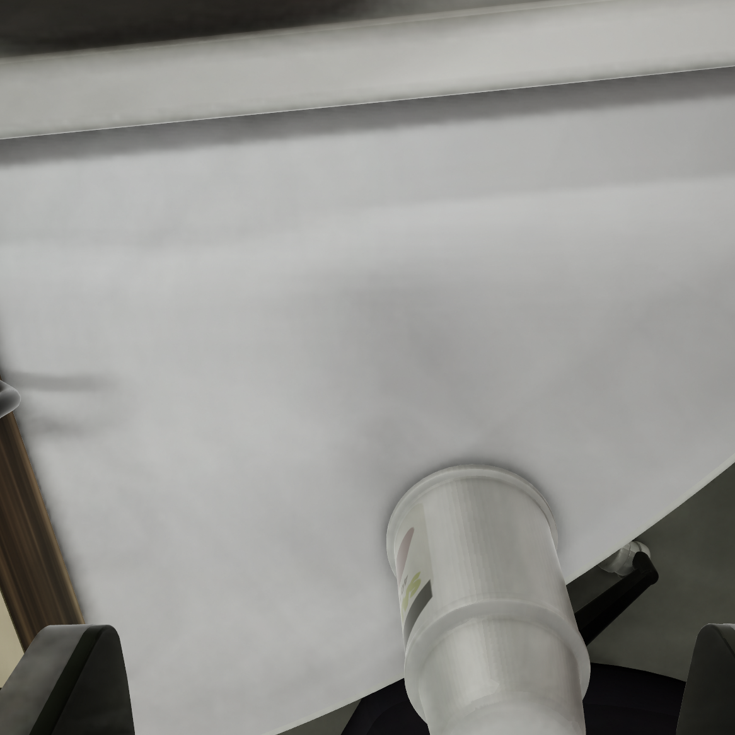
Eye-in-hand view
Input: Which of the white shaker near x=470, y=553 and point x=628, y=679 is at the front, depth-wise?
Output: The white shaker near x=470, y=553.
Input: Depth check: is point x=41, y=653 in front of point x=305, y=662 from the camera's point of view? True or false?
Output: True.
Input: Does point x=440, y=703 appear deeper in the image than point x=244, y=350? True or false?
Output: False.
